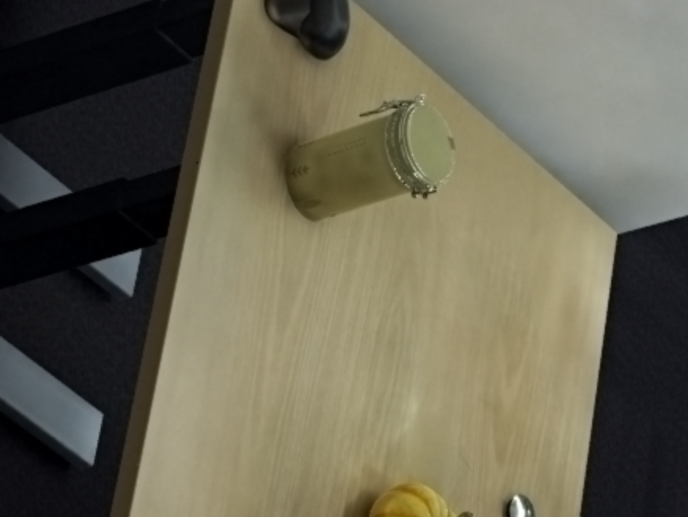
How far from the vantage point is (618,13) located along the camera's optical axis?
186.54 inches

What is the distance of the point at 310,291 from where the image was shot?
14.867 ft

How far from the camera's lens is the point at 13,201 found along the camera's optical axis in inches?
212.95

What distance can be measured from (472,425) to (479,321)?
5.17 inches

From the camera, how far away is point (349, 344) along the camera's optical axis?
4.568m

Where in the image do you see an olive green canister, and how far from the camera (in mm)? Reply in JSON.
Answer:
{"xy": [343, 162], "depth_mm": 4495}

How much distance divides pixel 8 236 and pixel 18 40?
59.8 centimetres

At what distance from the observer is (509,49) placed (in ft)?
15.845

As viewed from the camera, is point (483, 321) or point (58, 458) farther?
point (58, 458)

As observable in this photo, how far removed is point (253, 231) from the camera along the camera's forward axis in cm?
447.3

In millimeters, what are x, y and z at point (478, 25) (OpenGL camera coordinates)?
(154, 266, -4799)

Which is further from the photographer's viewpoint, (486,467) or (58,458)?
(58,458)

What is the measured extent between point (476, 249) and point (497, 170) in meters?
0.120

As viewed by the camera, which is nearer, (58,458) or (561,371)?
(561,371)

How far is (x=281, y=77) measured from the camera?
4579 mm

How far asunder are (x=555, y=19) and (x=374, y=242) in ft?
1.140

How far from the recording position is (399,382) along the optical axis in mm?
4629

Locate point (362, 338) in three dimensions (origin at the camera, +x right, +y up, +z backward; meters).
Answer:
(0.020, -0.088, -4.590)
